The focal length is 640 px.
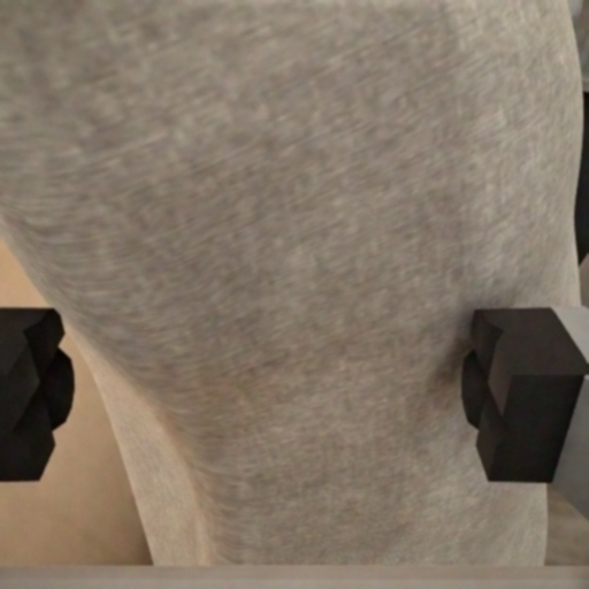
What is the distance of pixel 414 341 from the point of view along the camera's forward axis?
0.087 m

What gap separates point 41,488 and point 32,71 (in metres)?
0.292

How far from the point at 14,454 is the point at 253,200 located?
46 millimetres

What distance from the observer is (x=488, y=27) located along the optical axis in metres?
0.068

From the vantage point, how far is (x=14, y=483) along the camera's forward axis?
0.295m

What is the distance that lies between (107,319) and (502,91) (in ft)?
0.165

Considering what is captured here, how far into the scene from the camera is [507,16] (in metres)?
0.070

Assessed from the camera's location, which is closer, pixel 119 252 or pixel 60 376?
pixel 119 252

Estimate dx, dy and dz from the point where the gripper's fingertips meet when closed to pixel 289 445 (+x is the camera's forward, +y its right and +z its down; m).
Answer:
(0.003, 0.003, 0.016)

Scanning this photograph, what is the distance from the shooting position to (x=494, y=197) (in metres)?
0.078

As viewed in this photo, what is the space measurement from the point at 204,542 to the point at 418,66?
4.09 inches

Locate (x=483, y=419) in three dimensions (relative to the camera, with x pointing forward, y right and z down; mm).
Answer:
(84, 25, 16)

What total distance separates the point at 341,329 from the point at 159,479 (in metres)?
0.119

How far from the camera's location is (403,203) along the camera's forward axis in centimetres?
7.1

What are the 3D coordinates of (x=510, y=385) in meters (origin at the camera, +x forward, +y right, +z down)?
(0.074, 0.025, 0.011)

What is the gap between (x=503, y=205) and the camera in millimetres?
80

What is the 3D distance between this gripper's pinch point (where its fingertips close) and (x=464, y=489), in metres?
0.054

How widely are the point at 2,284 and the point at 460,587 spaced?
41.1 cm

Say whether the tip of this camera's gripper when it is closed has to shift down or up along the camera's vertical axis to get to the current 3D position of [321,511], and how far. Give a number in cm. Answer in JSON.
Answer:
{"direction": "down", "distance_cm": 3.1}

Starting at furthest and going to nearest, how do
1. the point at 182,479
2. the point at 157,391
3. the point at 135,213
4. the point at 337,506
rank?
the point at 182,479 > the point at 337,506 > the point at 157,391 > the point at 135,213

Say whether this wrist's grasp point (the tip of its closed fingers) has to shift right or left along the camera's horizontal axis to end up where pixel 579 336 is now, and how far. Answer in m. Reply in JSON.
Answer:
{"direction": "right", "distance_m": 0.039}

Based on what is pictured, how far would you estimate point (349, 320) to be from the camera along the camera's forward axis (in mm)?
80

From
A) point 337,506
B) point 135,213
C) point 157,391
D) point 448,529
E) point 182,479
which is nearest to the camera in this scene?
point 135,213

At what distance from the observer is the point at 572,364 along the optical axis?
0.074 meters

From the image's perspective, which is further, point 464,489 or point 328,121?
point 464,489

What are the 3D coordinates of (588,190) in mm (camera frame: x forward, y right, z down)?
(740, 342, -121)

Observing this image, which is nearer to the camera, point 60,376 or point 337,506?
point 60,376
